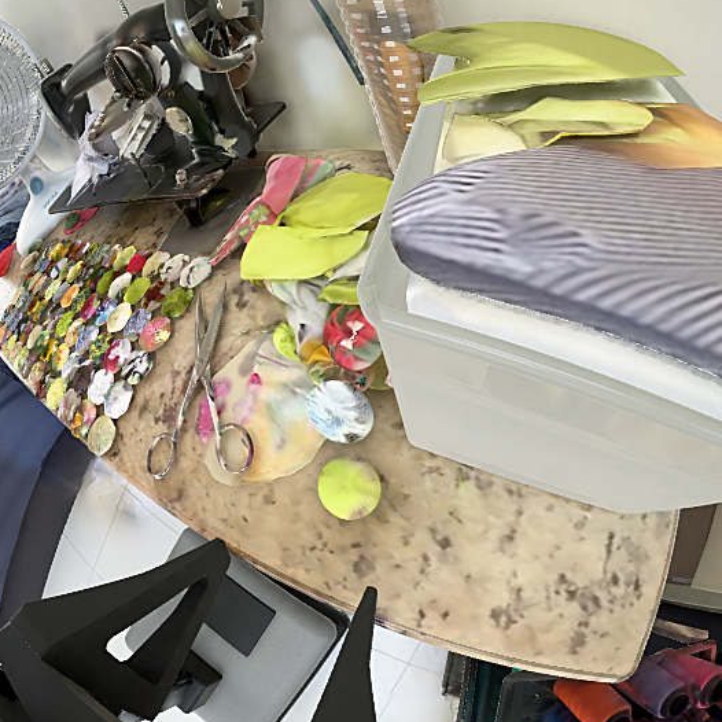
Of pixel (552,504) and pixel (529,692), which is a longer way from the camera?
=> pixel (529,692)
Of pixel (308,560) and the silver scissors at (205,342), which is a longer way from the camera?
=> the silver scissors at (205,342)
Of the black sewing machine at (179,55) and the white desk fan at (18,113), which is a longer way from the camera?
=> the white desk fan
Of pixel (65,522) and pixel (148,89), which is a longer way from the camera?
=> pixel (65,522)
Of the multicoloured fabric yo-yo patchwork at (135,371) and pixel (405,536), which is a longer way from the camera?
=> the multicoloured fabric yo-yo patchwork at (135,371)
I want to know how far the pastel printed fabric circle at (249,379) is from the camera. (in m)
=> approximately 0.256 metres
Where along the depth axis is pixel (363,209), counting from the camera in m?
=> approximately 0.242 metres
The silver scissors at (205,342) to pixel (405,536), how far in m?
=> approximately 0.205 metres
